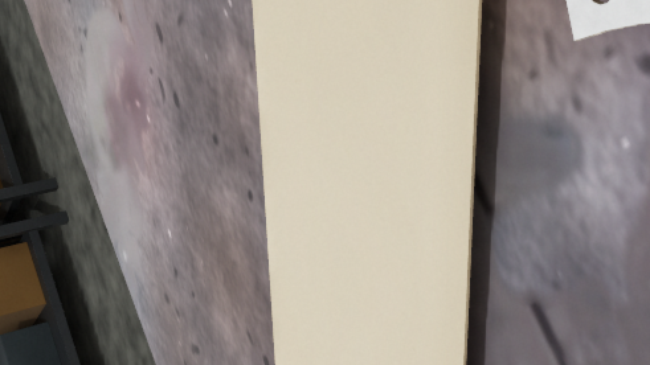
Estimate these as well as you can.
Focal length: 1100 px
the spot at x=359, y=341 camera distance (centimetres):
35.4
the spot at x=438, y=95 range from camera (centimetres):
28.5
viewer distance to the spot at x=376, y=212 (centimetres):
32.7
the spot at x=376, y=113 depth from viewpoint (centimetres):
31.5
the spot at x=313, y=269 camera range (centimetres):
37.0
